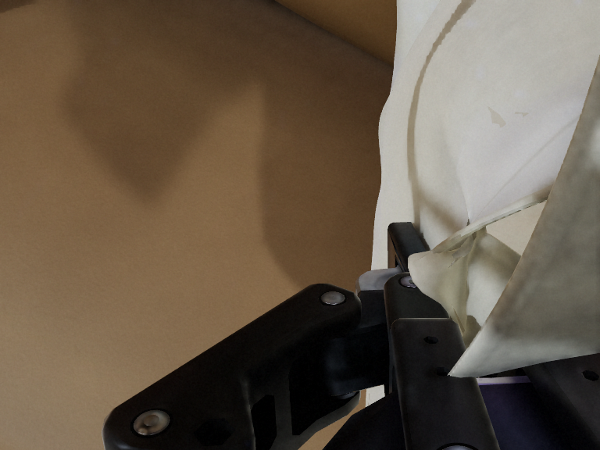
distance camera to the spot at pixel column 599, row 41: 3.8 inches
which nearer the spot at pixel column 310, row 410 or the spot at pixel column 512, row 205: The spot at pixel column 512, row 205
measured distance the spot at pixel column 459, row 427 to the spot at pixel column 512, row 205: 1.3 inches
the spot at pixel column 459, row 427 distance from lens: 3.0 inches
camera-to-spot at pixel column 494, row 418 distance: 3.5 inches
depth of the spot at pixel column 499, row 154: 3.8 inches
